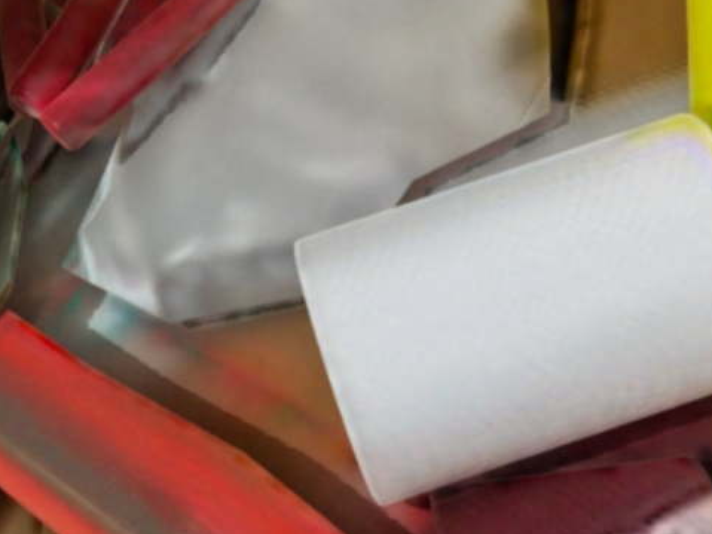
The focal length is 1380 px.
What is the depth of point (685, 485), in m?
0.186
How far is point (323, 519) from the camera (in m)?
0.182
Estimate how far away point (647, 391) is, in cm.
18.1
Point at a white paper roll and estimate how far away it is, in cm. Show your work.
Location: (628, 313)
Opposite edges: (502, 172), (590, 435)
Apparent size = √((590 - 502)² + (435 - 172)²) = 277 px
Physical size ≈ 3.7 cm
Distance = focal length × physical size / apparent size = 1380 × 3.7 / 277 = 18.4 cm
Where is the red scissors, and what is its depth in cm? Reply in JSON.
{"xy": [40, 67], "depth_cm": 23.7}
